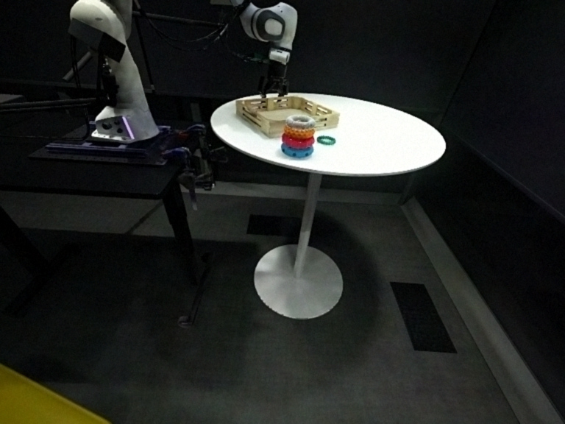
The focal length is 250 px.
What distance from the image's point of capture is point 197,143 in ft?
3.330

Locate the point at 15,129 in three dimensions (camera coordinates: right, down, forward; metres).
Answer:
(-1.094, -0.340, 1.015)

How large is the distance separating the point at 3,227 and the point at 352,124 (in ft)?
5.700

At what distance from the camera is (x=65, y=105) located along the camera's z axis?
475 millimetres

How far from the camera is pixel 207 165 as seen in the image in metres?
1.139

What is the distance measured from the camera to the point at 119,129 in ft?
2.820

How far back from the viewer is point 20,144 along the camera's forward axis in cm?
91.5

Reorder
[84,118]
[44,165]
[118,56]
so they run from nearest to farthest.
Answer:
1. [118,56]
2. [44,165]
3. [84,118]

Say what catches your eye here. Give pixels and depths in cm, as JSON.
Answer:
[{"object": "blue ring", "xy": [287, 152], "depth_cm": 71.0}, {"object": "wooden tray", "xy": [275, 121], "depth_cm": 80.5}, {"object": "orange ring", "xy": [290, 134], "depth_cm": 68.3}]

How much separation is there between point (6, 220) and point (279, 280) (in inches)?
58.25

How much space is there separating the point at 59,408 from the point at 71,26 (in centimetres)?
73.3

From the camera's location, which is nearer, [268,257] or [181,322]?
[181,322]

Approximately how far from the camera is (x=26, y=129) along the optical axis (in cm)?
101.5

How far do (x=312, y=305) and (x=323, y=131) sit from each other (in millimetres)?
1053

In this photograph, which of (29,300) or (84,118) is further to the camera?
(29,300)

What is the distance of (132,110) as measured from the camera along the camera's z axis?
0.841 m

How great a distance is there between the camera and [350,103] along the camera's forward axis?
1269 mm

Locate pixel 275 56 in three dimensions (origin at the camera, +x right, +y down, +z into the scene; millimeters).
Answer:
(-26, -584, 928)
